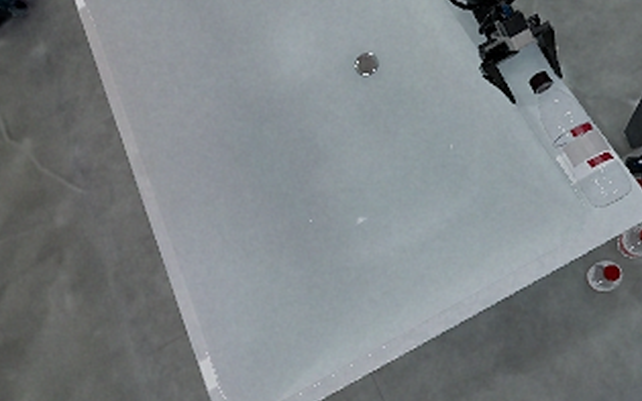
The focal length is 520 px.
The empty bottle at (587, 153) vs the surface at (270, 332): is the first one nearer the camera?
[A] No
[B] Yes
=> [B] Yes
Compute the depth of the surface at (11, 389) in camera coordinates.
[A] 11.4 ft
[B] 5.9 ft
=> [B] 5.9 ft
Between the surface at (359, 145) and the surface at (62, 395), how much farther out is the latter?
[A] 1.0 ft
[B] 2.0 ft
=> [A] 1.0 ft
